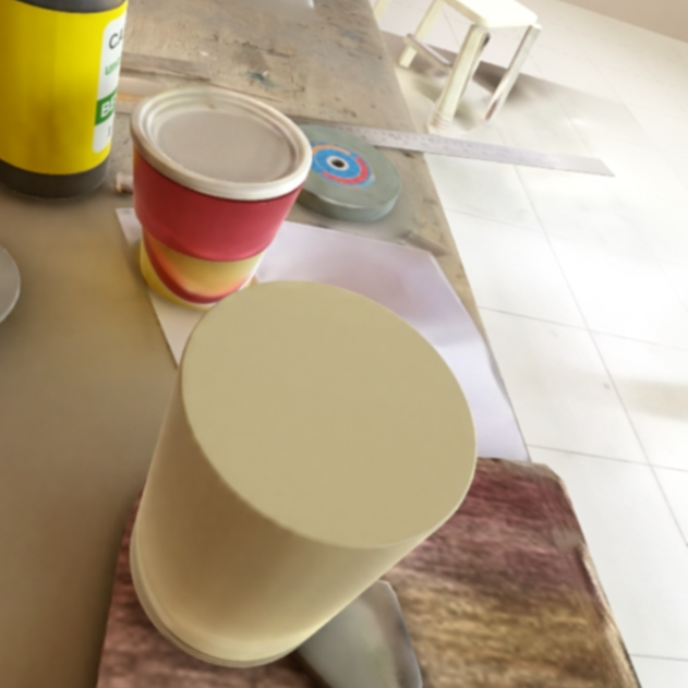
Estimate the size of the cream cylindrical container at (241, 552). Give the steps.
True size ≈ 15.4 cm
Edge pixels: (133, 580), (421, 335)
Apparent size = √((421 - 133)² + (580 - 335)²) = 378 px
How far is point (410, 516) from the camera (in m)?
0.189
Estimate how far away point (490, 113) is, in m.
2.549
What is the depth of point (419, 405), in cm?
21.8
